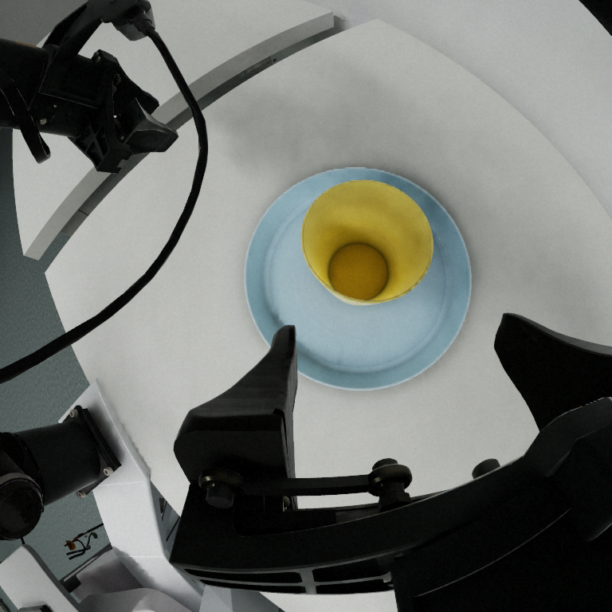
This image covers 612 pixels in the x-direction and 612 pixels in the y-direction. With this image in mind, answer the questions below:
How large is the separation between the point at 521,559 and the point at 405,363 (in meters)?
0.213

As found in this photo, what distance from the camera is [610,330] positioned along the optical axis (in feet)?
0.685

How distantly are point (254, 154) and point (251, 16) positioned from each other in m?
0.319

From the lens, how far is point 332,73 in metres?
0.280

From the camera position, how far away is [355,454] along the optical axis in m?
0.227

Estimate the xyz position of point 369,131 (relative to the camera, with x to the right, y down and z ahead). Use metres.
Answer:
(0.065, -0.178, 0.264)

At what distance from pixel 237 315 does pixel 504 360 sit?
0.670 feet

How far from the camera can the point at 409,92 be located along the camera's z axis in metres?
0.266

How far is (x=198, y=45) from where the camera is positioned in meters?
0.313

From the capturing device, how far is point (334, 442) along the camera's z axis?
0.230 meters

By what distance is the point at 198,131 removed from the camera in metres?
0.110

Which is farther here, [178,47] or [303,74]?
[178,47]

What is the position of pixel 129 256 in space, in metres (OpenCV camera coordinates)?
(-0.186, -0.052, 0.273)

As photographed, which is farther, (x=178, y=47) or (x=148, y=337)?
(x=178, y=47)

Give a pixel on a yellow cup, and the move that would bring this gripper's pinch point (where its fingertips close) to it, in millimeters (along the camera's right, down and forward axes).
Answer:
[347,252], offset (-11, -58, 122)

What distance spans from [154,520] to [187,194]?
0.374m

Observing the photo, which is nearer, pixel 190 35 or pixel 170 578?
pixel 170 578

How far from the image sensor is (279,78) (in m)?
0.286
